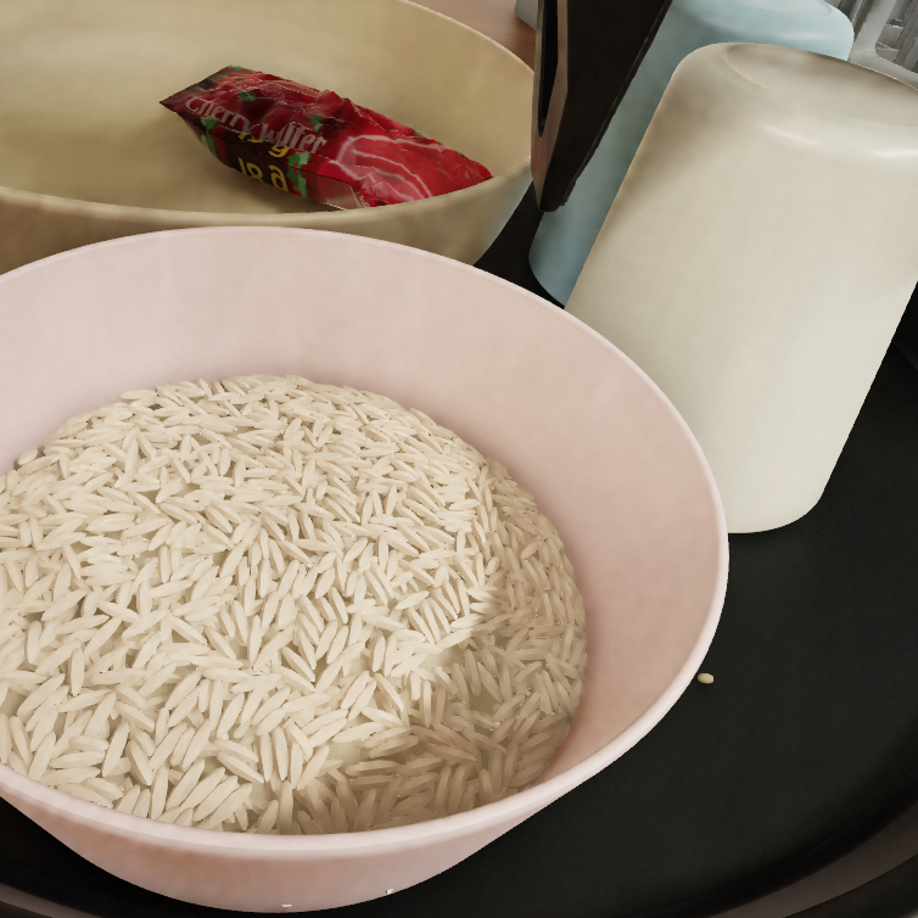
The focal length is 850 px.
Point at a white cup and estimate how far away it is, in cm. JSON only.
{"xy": [754, 258], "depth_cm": 15.6}
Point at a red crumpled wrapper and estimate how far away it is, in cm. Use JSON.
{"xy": [275, 128], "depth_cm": 26.6}
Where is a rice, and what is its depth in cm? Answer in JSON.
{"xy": [352, 617], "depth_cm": 13.1}
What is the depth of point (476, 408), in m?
0.17
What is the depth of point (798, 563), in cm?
18.8
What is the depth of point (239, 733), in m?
0.12
